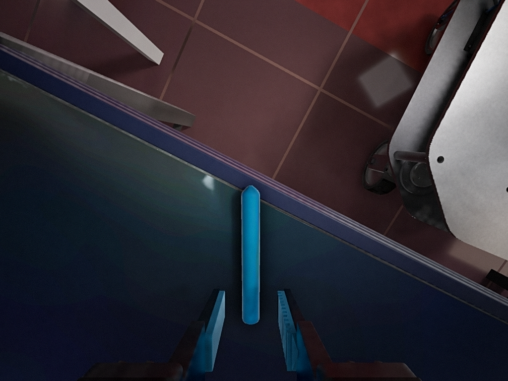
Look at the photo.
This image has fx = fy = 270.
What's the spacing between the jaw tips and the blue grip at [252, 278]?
2.1 cm
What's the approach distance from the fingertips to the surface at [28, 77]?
1.0 cm
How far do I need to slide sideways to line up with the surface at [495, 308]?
right 17.7 cm
